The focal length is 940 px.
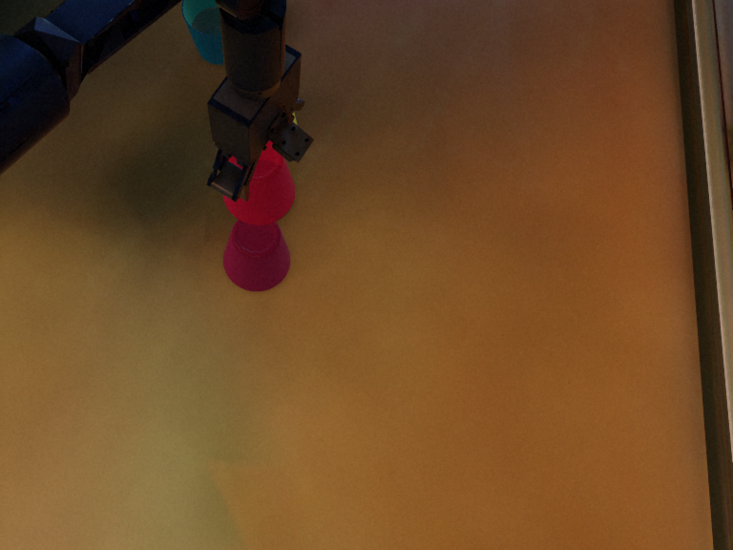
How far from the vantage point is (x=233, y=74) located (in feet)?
2.376

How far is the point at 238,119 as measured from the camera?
0.755 meters

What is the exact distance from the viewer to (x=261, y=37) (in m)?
0.664

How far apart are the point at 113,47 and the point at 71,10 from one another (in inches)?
1.36

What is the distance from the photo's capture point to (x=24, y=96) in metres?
0.503

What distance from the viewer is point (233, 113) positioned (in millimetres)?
756

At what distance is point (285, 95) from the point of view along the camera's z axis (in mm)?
805

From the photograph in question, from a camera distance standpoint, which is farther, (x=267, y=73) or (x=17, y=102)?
(x=267, y=73)

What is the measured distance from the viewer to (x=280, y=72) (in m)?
0.733

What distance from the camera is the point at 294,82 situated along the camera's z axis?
0.808m

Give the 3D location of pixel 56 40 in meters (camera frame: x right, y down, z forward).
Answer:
(-0.174, -0.132, 0.527)

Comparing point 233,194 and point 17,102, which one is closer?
point 17,102

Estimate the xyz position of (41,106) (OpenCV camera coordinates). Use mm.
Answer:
(-178, -92, 512)

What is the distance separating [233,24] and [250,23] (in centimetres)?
1.2

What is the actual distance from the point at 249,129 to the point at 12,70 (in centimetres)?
27.5

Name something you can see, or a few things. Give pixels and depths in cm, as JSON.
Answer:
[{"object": "magenta plastic cup", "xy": [244, 258], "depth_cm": 100.4}]

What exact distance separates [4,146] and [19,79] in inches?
1.47

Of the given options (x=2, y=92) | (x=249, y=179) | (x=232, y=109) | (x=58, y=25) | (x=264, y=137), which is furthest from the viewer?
(x=249, y=179)
